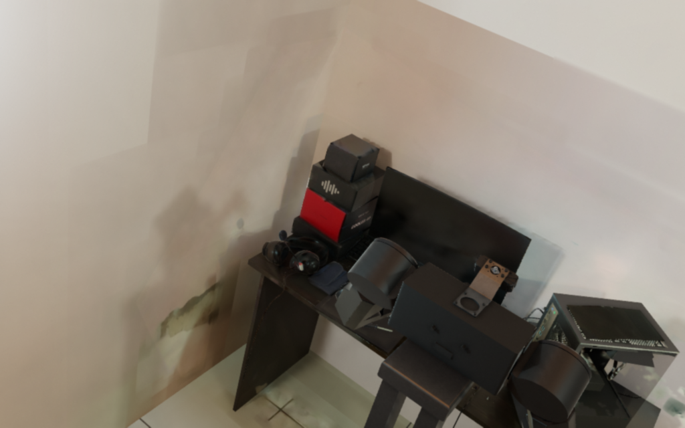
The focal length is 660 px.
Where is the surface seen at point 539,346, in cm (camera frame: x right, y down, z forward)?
(38.1, 25.5, 128.1)

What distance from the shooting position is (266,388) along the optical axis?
2836 mm

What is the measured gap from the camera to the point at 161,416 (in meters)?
2.600

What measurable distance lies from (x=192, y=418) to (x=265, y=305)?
1.955 ft

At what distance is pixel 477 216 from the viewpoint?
7.019 feet

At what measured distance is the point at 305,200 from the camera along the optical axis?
244.0 cm

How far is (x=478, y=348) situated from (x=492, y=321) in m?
0.060

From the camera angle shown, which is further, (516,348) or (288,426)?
(288,426)

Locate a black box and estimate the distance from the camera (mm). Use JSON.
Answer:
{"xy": [348, 166], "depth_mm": 2299}

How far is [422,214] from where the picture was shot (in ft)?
7.404

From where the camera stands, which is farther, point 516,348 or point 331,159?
point 331,159

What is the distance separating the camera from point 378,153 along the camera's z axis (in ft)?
7.813

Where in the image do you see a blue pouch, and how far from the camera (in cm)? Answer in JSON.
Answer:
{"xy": [320, 280], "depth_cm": 228.9}

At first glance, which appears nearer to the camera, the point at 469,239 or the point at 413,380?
the point at 413,380

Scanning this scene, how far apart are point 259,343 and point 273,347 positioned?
0.140m

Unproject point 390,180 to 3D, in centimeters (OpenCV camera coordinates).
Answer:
(16.5, -11.3, 225.8)

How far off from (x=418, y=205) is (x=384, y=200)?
13.0 cm

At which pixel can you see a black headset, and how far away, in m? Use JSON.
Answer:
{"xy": [275, 251], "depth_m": 2.272}

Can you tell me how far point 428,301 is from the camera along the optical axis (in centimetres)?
130.2

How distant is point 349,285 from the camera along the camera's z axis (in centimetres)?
158.9
